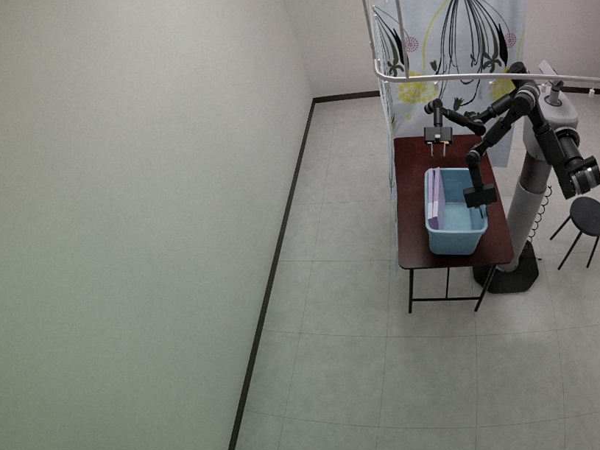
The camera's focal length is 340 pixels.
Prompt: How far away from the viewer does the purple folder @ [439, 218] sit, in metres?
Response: 1.51 metres

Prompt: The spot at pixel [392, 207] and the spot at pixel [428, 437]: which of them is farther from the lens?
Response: the spot at pixel [392, 207]

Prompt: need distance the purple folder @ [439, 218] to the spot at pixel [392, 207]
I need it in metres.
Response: 1.28 metres

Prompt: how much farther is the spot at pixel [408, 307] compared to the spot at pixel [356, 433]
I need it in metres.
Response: 0.43 metres

